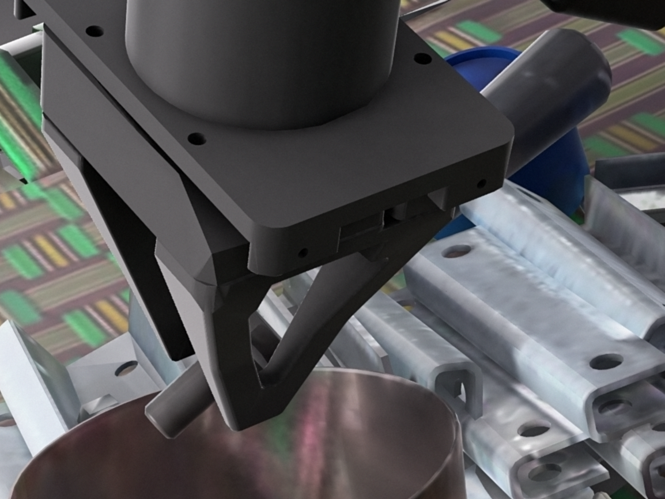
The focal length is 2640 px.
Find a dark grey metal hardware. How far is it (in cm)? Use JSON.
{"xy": [179, 398], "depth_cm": 62.0}
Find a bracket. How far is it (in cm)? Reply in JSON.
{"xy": [551, 352], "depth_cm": 82.5}
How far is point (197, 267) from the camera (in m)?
0.544
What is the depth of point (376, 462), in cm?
67.9
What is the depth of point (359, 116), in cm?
54.5
